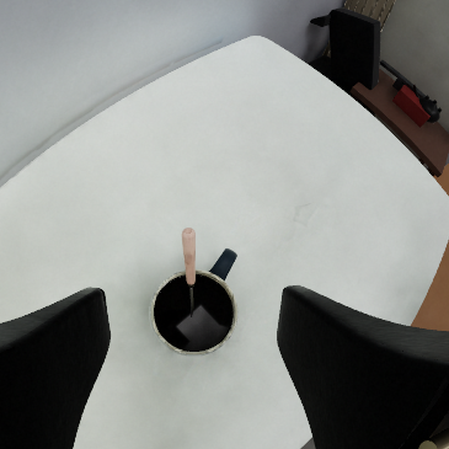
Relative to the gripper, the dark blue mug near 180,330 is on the left.
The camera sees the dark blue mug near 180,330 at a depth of twenty-six centimetres.
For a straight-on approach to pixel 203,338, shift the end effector one centimetre right and twelve centimetres down.
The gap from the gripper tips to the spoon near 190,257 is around thirteen centimetres.
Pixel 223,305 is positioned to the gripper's right.
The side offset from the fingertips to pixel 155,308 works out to four centimetres left.
